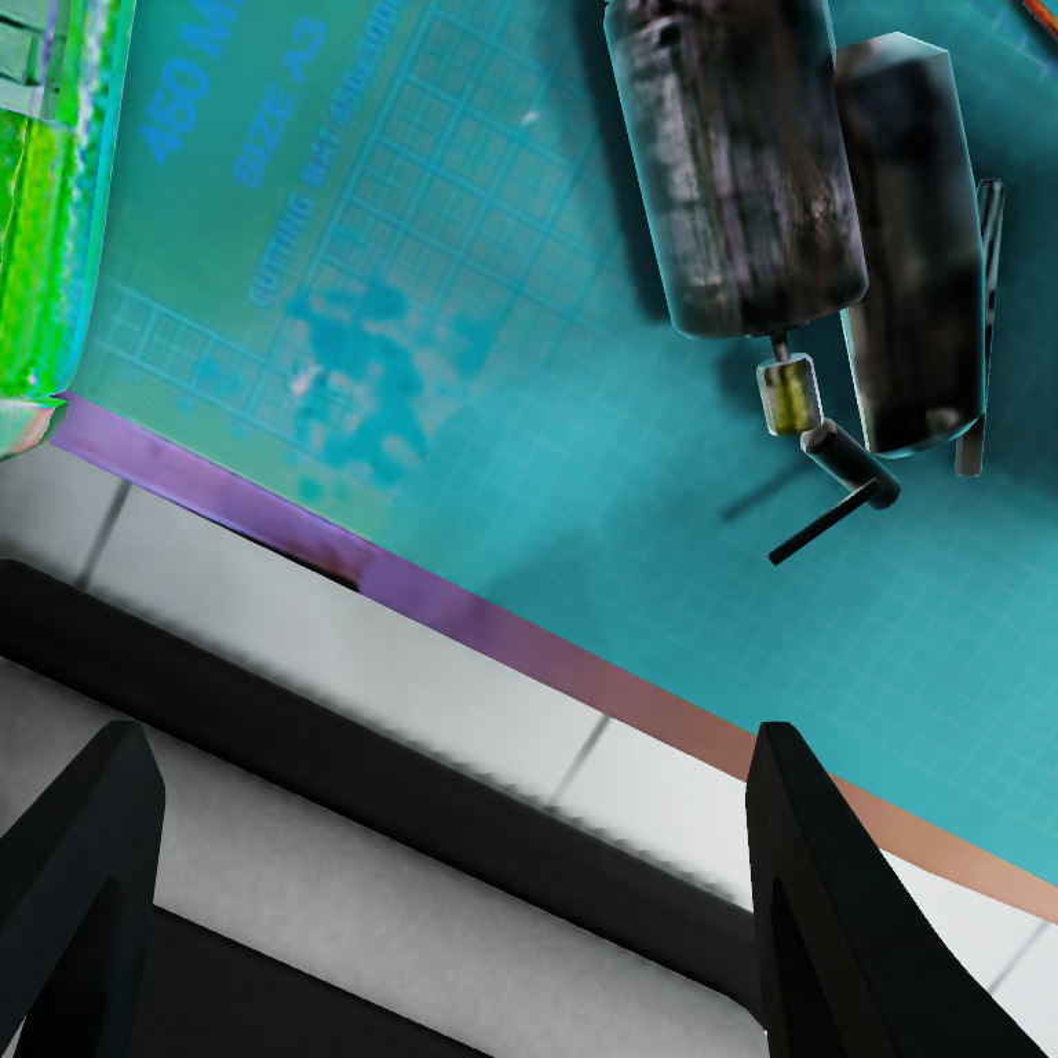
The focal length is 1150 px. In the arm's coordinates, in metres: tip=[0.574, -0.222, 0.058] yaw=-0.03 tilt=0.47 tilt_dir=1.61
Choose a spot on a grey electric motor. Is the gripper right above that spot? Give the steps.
Grey electric motor: pixel (768, 234)
Where the gripper would land: (496, 533)
Offset right in the image: about 0.037 m
Offset up in the image: about 0.051 m
Image right, in the arm's axes = (cos(yaw), sin(yaw)) = (cos(-0.03), sin(-0.03)) = (1.000, -0.030)
Image up, in the arm's axes = (-sin(yaw), cos(yaw)) = (0.030, 1.000)
Move = offset right * image right + offset up * image up = 0.037 * (1.000, -0.030) + 0.051 * (0.030, 1.000) = (0.039, 0.050) m
Goal = tip + move = (0.574, -0.222) + (0.039, 0.050) = (0.613, -0.172) m
Distance to move = sqrt(0.039^2 + 0.050^2) = 0.063 m
Lined up (within 0.02 m)? 0.063 >= 0.02, so no
